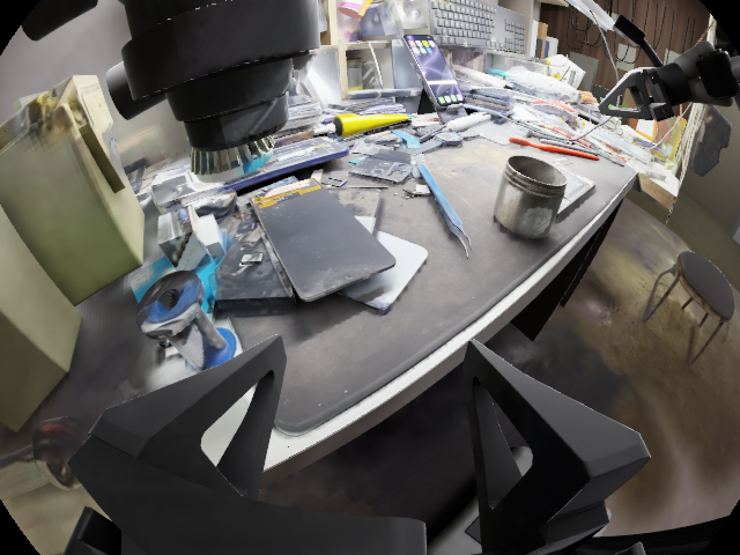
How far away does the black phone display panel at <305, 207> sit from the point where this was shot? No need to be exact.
Approximately 25 centimetres.
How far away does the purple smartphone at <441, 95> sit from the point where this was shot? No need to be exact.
Approximately 42 centimetres.
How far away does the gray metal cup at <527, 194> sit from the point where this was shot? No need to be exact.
Approximately 21 centimetres.
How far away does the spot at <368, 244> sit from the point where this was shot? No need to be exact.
Approximately 21 centimetres.
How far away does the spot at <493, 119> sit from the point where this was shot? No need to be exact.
Approximately 48 centimetres.
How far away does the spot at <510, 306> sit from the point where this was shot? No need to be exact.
Approximately 20 centimetres.
